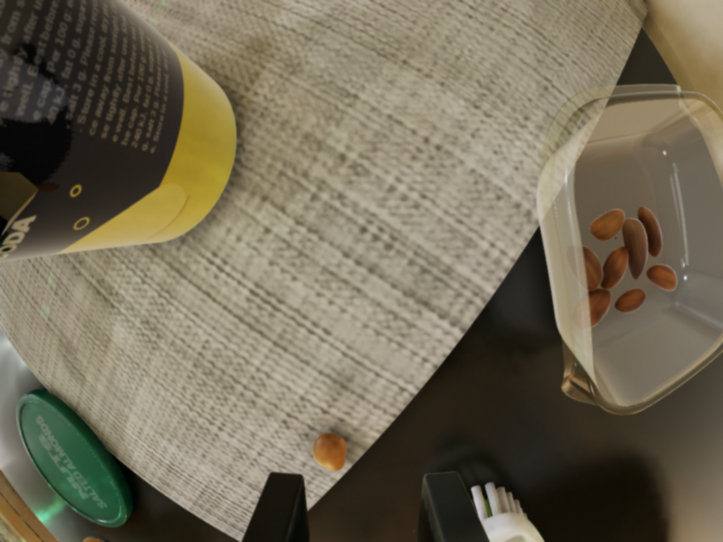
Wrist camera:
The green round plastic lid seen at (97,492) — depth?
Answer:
about 113 mm
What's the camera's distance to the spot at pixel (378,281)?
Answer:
about 101 mm
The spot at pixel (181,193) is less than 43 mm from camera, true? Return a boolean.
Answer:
false
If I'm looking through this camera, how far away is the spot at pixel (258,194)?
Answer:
about 98 mm
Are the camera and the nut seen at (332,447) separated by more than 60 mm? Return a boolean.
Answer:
true
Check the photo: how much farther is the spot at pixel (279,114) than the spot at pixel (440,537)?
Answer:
about 52 mm
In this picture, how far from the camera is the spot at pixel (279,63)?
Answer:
about 93 mm
